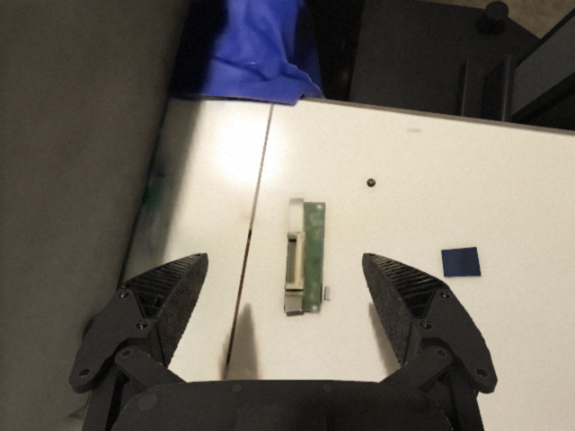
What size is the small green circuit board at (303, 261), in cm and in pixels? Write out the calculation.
Physical span: about 9.2 cm
Opposite edges: (302, 311), (306, 202)
Span in pixels = sqrt((306 - 302)^2 + (311 - 202)^2) = 109 px
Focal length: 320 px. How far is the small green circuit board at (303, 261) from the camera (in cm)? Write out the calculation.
Depth = focal length * physical span / span in pixels = 320 * 9.2 / 109 = 27.0 cm
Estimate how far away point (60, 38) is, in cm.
17.4
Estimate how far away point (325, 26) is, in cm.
111.4
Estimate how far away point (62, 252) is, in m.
0.204
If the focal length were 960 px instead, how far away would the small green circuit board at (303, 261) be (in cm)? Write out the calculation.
Depth = focal length * physical span / span in pixels = 960 * 9.2 / 109 = 81.0 cm
